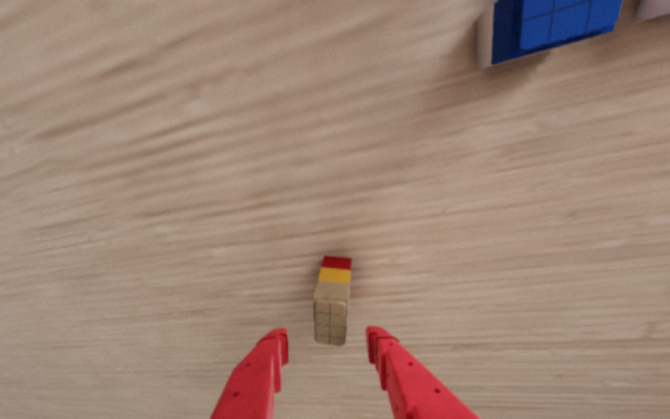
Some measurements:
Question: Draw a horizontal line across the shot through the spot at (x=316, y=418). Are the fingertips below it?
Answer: No.

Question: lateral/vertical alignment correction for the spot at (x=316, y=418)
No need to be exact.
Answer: Move 2 cm to the left and 16 cm down.

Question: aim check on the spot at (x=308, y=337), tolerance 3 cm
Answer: no

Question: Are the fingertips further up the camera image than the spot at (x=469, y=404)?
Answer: Yes.

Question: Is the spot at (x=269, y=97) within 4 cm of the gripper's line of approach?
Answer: no

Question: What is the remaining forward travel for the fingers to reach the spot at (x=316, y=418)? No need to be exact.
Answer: Estimated 11 cm.

